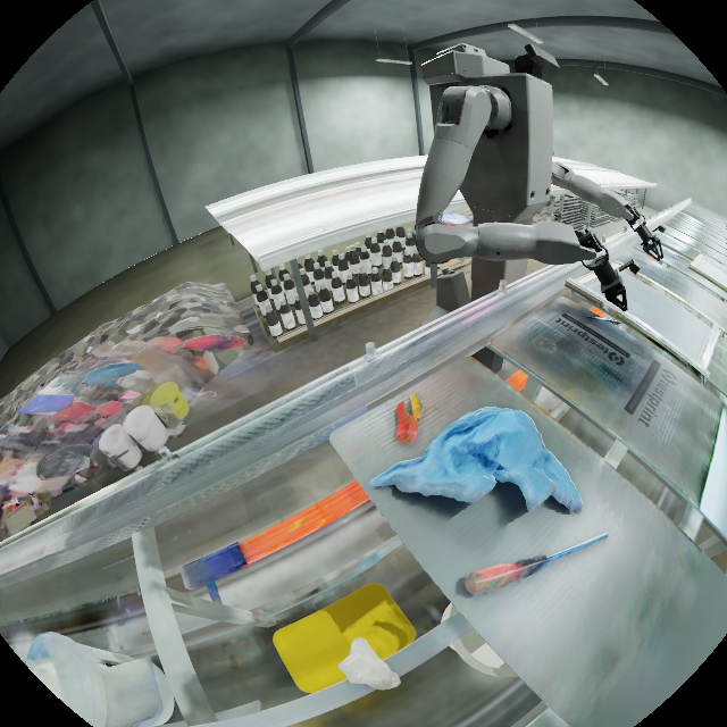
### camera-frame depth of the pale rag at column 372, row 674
Somewhere near 0.272 m.

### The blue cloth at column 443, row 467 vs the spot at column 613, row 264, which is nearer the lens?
The blue cloth at column 443, row 467 is nearer.

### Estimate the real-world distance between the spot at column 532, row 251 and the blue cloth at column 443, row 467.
Looks like 0.594 m.

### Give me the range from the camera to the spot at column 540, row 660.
Depth: 0.239 m.

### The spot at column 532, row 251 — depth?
It's 0.694 m away.

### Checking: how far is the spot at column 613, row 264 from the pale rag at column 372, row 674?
~1.558 m

